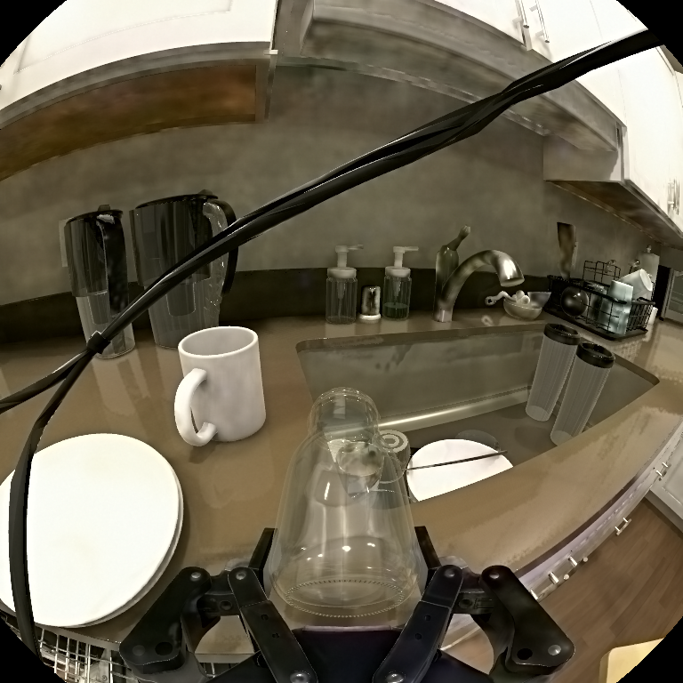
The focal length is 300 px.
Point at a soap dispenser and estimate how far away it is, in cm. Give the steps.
Pixel: (392, 291)
Endpoints: (393, 318), (403, 247)
Size in pixels = sqrt((403 - 393)^2 + (318 - 247)^2) = 72 px
Real size: about 16.1 cm
Distance = focal length * real size / size in pixels = 300 * 16.1 / 72 = 67.1 cm
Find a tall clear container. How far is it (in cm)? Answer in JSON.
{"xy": [582, 403], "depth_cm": 49.7}
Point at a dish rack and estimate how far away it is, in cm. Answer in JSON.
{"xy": [578, 309], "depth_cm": 69.2}
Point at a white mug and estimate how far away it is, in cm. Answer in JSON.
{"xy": [234, 361], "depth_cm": 25.8}
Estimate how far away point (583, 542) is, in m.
0.311
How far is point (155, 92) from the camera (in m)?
0.302
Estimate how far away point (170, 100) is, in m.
0.347
